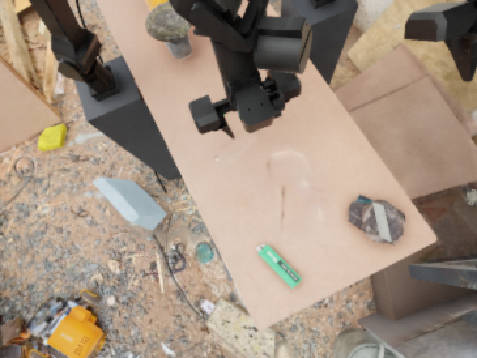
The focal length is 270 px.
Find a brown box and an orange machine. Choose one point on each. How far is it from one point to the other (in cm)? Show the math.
Brown box: at (392, 69), depth ≈ 99.2 cm
Orange machine: at (65, 339), depth ≈ 94.5 cm
Gap in the image plane ≈ 154.2 cm
Depth gap = 99.2 - 94.5 = 4.7 cm
Straight-line distance = sqrt(gap in the image plane^2 + depth gap^2) = sqrt(154.2^2 + 4.7^2) = 154.3 cm
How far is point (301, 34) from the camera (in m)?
0.301
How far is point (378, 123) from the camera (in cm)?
95.9
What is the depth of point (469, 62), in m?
0.331
